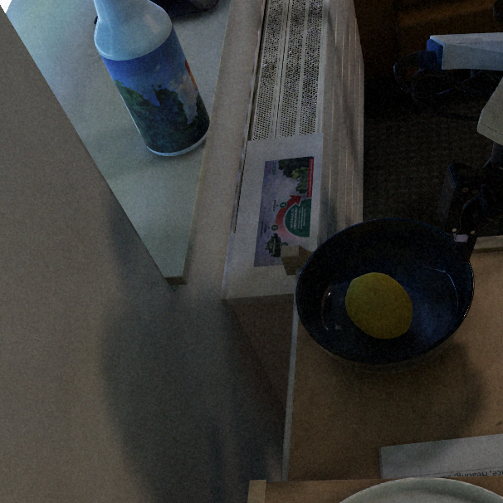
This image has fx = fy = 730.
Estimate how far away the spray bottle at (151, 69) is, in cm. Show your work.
True span ≈ 8.5 cm
Edges: (114, 84), (184, 56)
Apparent span = √((184 - 114)² + (84 - 56)²) = 75 px
Distance = focal length × true span / apparent span = 730 × 8.5 / 75 = 82.7 cm
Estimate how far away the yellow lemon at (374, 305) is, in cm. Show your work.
True span ≈ 6.9 cm
Edges: (345, 305), (411, 305)
Apparent span = 411 - 345 = 66 px
Distance = focal length × true span / apparent span = 730 × 6.9 / 66 = 76.3 cm
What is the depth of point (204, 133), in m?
0.90
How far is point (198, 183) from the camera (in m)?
0.87
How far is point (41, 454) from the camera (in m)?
0.54
